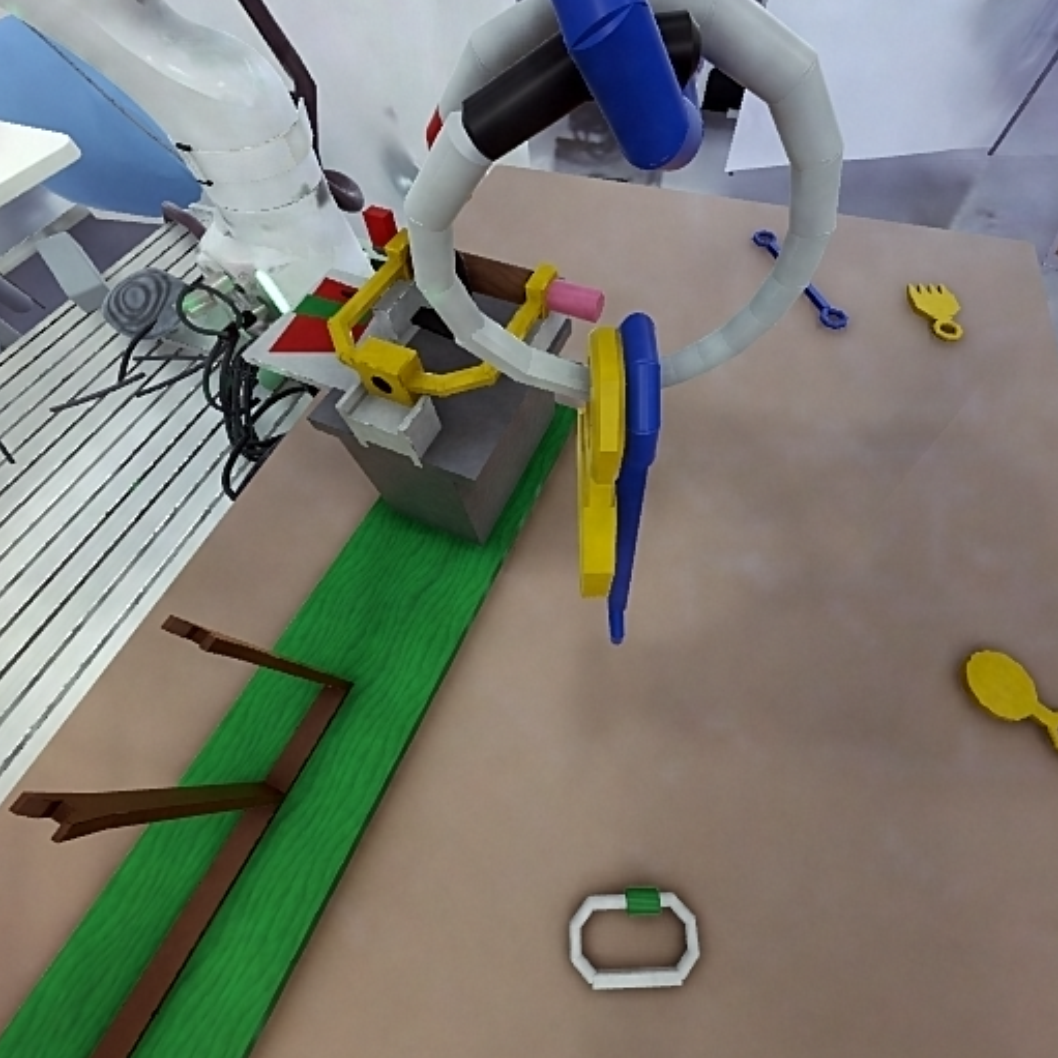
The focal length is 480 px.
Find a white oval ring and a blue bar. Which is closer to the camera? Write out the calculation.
White oval ring: at (649, 976), depth ~ 21.4 cm
Blue bar: at (607, 30), depth ~ 2.6 cm
Depths: 2.6 < 21.4
Answer: blue bar
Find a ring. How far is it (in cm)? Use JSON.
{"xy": [483, 104], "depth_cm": 3.5}
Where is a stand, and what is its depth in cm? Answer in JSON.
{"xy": [135, 1030], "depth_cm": 20.1}
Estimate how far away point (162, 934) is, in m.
0.220
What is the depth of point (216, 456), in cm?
50.9
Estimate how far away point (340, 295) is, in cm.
29.6
